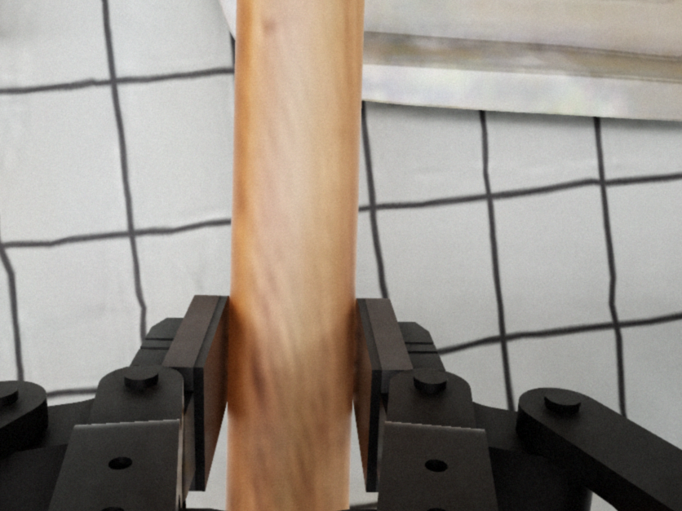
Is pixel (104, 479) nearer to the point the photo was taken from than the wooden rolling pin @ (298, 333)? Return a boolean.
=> true
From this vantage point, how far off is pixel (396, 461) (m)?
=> 0.084 metres, roughly.
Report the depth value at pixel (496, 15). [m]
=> That's 0.241 metres.
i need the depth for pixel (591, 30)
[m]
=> 0.244 metres from the camera.
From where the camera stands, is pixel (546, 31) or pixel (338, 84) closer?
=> Pixel (338, 84), it seems.
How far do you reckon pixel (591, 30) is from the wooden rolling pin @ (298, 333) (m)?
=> It comes to 0.160 metres.
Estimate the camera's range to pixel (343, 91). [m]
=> The camera is 0.144 metres from pixel (343, 91).
